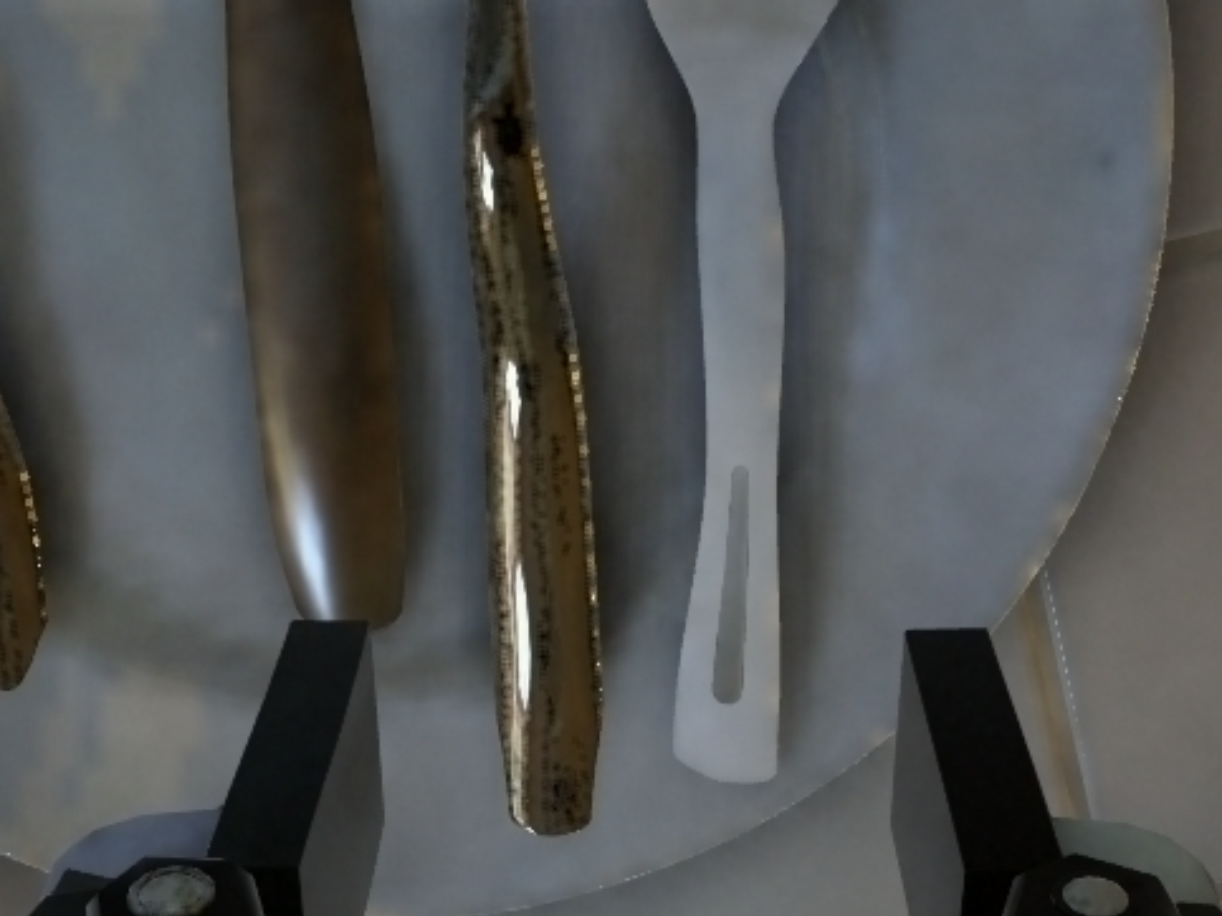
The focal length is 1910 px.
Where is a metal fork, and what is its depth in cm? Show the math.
Pixel: (555, 476)
Endpoints: (483, 420), (584, 414)
Size in pixels = √((584 - 483)² + (420 - 414)²) = 101 px
Physical size ≈ 1.3 cm
Distance = focal length × physical size / size in pixels = 1910 × 1.3 / 101 = 24.6 cm
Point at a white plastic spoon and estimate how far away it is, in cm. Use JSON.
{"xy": [722, 659], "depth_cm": 25.5}
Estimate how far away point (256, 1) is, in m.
0.229
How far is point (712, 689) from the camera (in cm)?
25.7
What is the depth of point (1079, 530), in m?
0.271
